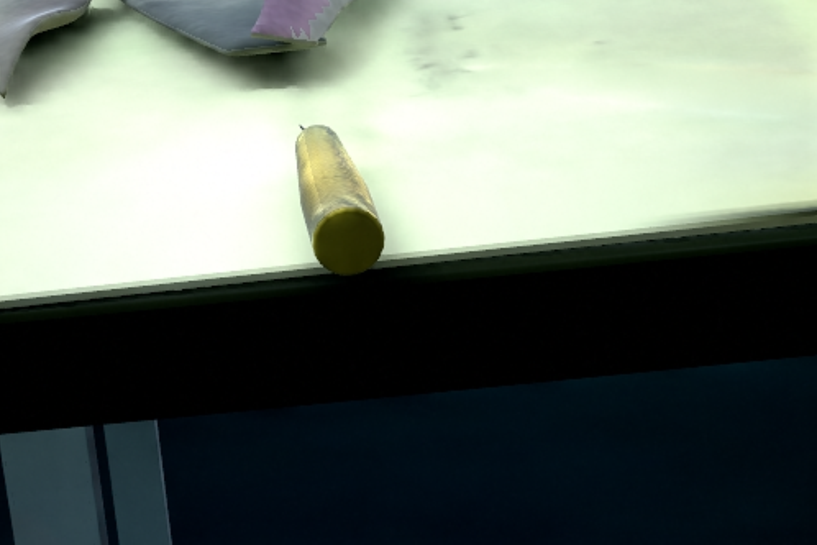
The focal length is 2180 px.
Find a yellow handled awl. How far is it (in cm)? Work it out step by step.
Position in the image: (346, 204)
Edge pixels: (302, 207), (367, 188)
Size in the image = sqrt((367 - 302)^2 + (207 - 188)^2) = 68 px
Physical size: about 1.7 cm
Depth = focal length * physical size / size in the image = 2180 * 1.7 / 68 = 54.5 cm
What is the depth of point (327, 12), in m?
0.680
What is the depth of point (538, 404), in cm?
229.2
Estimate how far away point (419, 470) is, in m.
2.188
